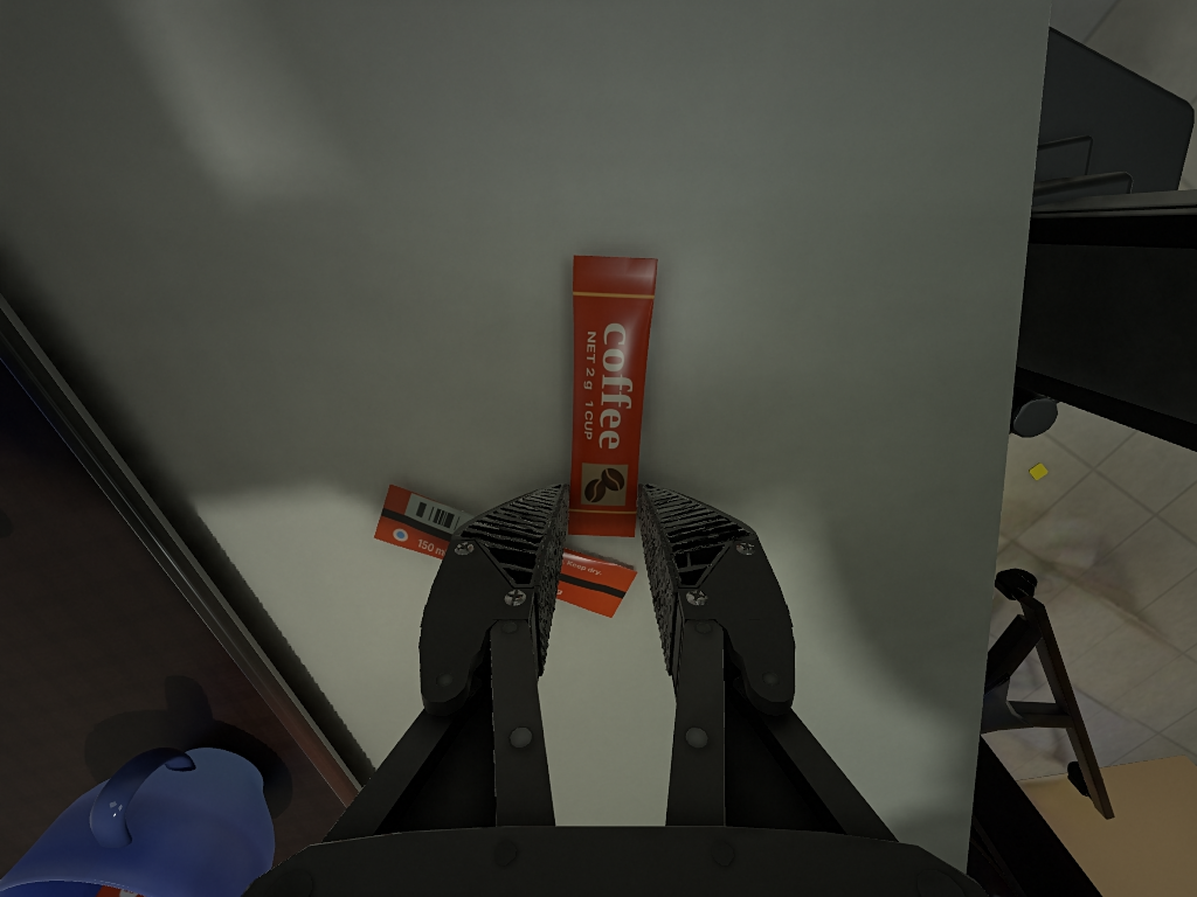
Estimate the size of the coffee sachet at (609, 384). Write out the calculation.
True size: about 9.7 cm
Opposite edges: (603, 535), (615, 257)
Apparent size = sqrt((615 - 603)^2 + (535 - 257)^2) = 278 px
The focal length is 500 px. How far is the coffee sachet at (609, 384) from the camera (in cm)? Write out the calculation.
Depth = focal length * true size / apparent size = 500 * 9.7 / 278 = 17.4 cm
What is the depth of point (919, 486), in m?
0.185
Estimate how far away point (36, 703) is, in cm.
22.4
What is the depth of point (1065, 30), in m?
0.717
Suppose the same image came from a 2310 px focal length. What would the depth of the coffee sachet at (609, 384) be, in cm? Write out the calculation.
Depth = focal length * true size / apparent size = 2310 * 9.7 / 278 = 80.6 cm
